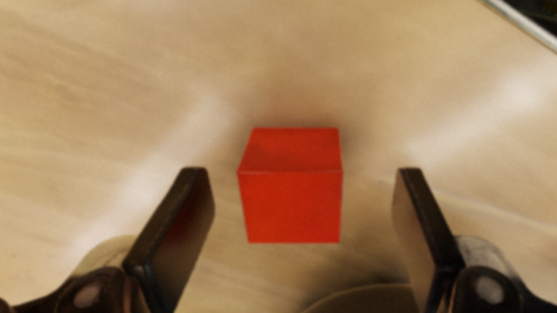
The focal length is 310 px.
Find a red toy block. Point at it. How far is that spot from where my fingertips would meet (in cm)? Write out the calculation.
Where the fingertips would meet: pixel (301, 179), depth ≈ 11.1 cm
Red toy block: pixel (277, 204), depth ≈ 10.0 cm
Ahead = object depth − fingertip depth = 10.0 − 11.1 = -1.1 cm
Right of the fingertips ≈ -0.7 cm
Down from the fingertips ≈ 0.6 cm
Total distance = √(ahead² + right² + down²) = √((-1.1)² + (-0.7)² + 0.6²) = 1.4 cm
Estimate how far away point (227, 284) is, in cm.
16.7
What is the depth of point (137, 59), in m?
0.105
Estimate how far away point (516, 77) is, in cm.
10.7
